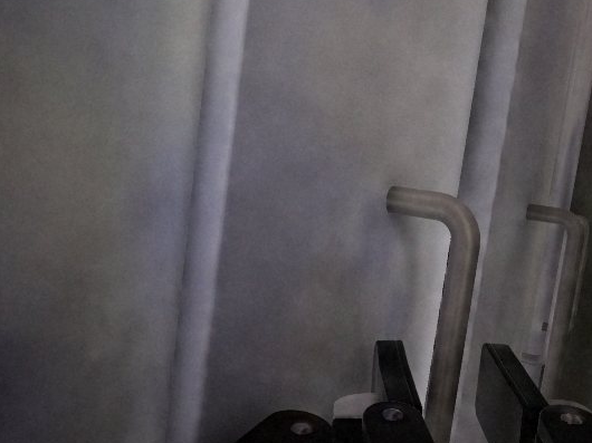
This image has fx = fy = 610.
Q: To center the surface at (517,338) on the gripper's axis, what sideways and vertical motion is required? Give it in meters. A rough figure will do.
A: 0.07 m to the right; 0.06 m down.
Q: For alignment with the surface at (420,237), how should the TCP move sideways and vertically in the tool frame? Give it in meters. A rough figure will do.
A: 0.00 m to the left; 0.03 m up.
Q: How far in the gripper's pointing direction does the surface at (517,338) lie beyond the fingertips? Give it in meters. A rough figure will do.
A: 0.15 m.
